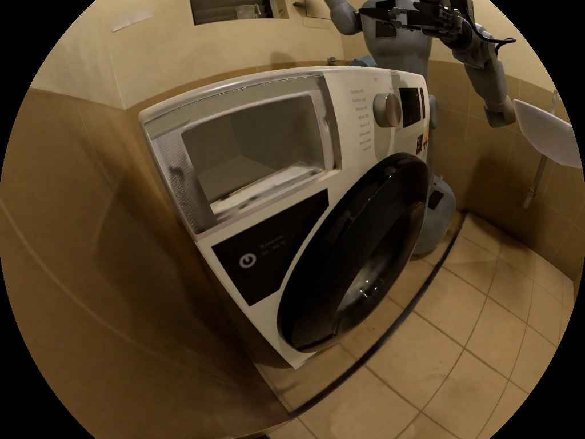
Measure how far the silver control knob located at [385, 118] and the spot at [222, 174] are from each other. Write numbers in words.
Three hundred thirteen millimetres.
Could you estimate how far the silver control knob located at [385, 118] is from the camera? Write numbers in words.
Two hundred thirty-four millimetres.
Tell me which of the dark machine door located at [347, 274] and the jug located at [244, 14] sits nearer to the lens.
The dark machine door.
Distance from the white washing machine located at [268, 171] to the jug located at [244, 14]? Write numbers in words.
One thousand one hundred ninety-two millimetres.
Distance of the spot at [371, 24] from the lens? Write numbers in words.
Four hundred twenty-eight millimetres.
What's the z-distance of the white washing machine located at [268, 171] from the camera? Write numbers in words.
Three hundred fifty-four millimetres.
